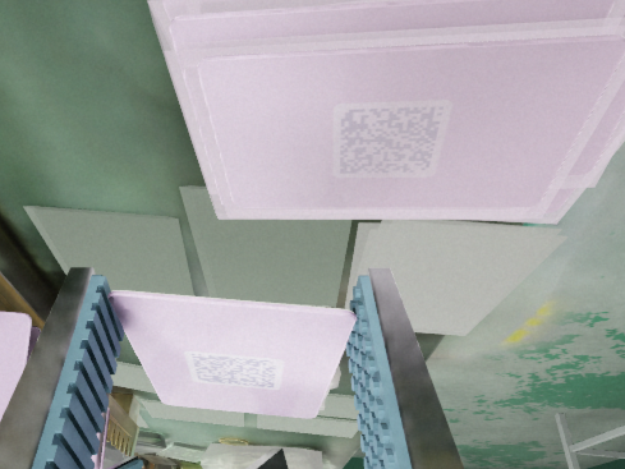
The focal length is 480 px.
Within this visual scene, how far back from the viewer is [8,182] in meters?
0.170

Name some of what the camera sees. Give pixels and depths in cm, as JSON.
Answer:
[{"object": "purple card", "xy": [198, 358], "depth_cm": 12.8}]

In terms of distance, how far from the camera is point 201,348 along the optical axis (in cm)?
12.1

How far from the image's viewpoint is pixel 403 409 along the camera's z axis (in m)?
0.085

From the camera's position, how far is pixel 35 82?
0.131 metres

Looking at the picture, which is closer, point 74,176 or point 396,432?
point 396,432

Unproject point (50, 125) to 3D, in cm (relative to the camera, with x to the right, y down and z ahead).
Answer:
(-8.6, -3.6, 14.6)

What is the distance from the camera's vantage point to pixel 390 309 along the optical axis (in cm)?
9.8

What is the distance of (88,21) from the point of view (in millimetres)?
115

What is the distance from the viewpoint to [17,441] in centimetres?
7.3

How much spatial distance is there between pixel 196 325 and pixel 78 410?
32mm

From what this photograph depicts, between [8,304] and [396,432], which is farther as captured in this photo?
[8,304]

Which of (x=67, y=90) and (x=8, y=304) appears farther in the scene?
(x=8, y=304)

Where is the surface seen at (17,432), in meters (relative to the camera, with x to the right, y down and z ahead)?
(-0.048, 0.032, 0.074)

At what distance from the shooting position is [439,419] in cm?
8.4

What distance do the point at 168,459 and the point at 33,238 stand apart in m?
0.541

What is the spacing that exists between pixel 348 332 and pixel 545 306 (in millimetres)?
1986
